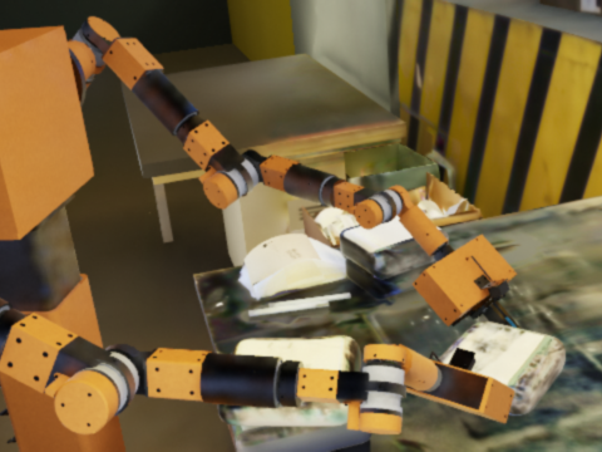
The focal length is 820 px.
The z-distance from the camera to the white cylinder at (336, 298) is 1.53 meters.
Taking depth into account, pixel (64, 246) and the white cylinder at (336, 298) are 0.50 meters apart.
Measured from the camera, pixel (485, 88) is 2.83 meters away.
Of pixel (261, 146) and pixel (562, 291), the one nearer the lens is pixel (562, 291).
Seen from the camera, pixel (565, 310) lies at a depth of 1.43 meters.
